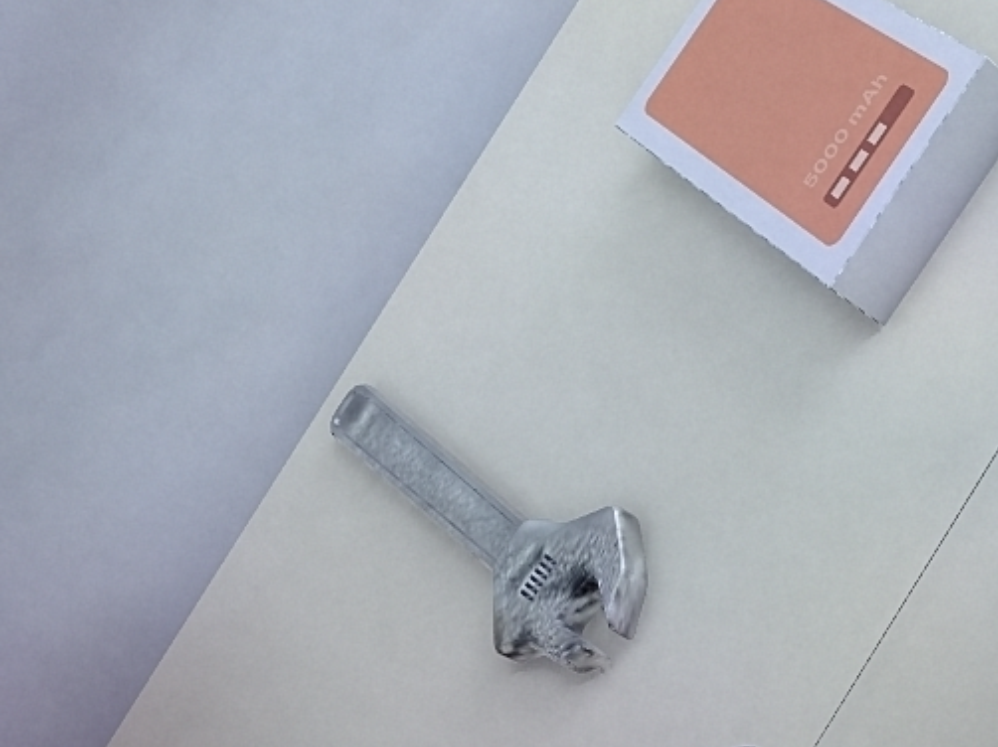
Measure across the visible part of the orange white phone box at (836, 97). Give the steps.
Physical size ≈ 10.0 cm
Endpoints: (749, 226), (899, 7)
Size in the image = √((899 - 749)² + (226 - 7)²) = 265 px
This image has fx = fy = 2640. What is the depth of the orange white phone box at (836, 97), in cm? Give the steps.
Depth = focal length · physical size / size in the image = 2640 · 10.0 / 265 = 99.6 cm
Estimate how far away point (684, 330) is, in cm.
103.8
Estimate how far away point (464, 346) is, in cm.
113.9
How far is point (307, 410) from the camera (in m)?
1.203
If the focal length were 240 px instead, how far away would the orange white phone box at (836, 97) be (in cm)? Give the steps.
Depth = focal length · physical size / size in the image = 240 · 10.0 / 265 = 9.1 cm
